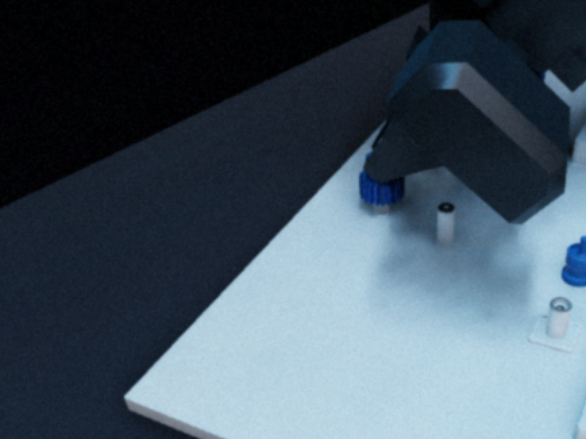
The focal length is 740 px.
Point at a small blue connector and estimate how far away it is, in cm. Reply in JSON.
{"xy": [579, 274], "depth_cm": 31.4}
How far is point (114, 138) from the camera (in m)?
0.82
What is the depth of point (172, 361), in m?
0.30
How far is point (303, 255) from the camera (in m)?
0.34
